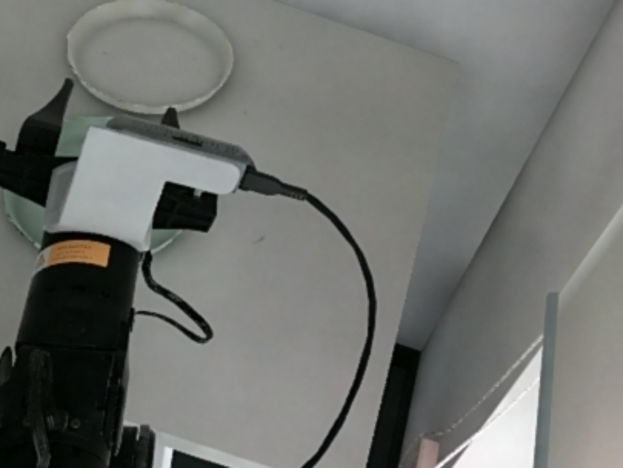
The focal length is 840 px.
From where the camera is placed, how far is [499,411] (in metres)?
0.948

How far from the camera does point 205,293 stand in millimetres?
815

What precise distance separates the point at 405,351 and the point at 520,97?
2.145 ft

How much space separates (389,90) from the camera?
3.408 feet

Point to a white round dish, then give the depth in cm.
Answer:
(116, 66), 96.9 cm

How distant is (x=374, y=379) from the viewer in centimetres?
79.2

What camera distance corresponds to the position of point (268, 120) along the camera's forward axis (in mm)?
968

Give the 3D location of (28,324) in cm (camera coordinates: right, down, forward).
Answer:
(-14.8, 4.6, 46.1)

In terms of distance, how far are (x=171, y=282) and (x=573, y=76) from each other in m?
0.587

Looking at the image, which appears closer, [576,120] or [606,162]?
[606,162]

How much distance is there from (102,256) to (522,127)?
0.798 metres

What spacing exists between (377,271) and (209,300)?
0.173 metres

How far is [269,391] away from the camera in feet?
2.514

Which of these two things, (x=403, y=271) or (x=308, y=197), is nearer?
(x=308, y=197)

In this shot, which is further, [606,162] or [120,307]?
[606,162]

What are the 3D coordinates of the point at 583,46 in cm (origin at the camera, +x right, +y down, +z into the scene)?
(34.3, -23.5, 102.8)

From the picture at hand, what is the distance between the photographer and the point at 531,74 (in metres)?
1.081

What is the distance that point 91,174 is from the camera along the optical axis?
471 mm
